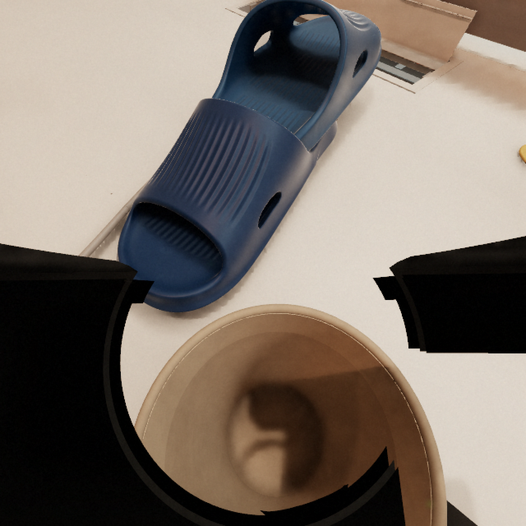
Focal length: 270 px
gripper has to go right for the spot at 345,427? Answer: yes
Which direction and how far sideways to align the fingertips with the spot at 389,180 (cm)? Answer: 12 centimetres right
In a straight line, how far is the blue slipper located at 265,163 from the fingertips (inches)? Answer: 7 inches
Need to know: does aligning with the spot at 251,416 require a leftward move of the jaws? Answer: yes
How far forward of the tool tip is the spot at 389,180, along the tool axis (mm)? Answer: 189 millimetres
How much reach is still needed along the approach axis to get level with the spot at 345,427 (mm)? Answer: 21 millimetres
